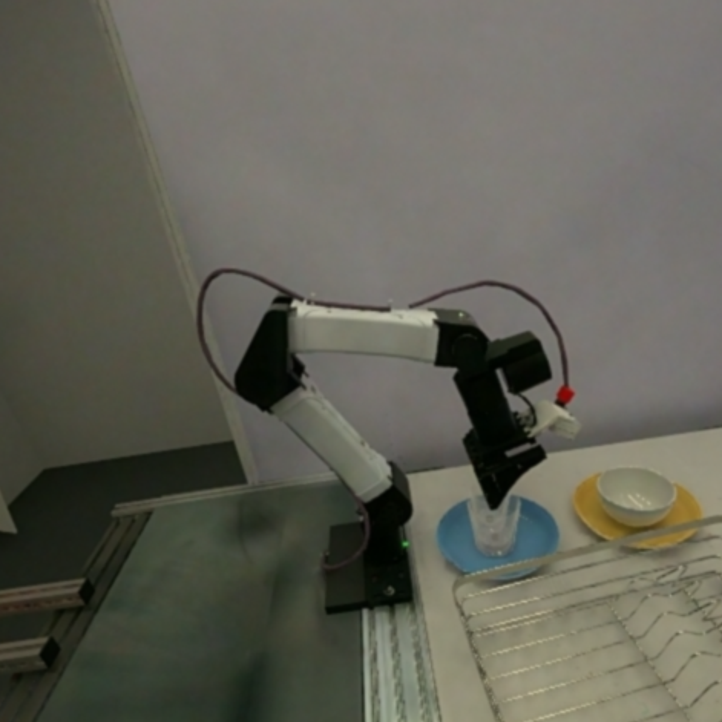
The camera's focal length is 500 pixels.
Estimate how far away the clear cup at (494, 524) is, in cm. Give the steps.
Physical size ≈ 7.0 cm
Edges: (472, 528), (516, 522)
Size in pixels = √((516 - 472)² + (528 - 522)²) = 44 px
Depth = focal length × physical size / size in pixels = 500 × 7.0 / 44 = 79.5 cm
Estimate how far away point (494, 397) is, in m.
0.660
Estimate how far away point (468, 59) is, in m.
0.767
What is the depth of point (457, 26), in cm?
75.0
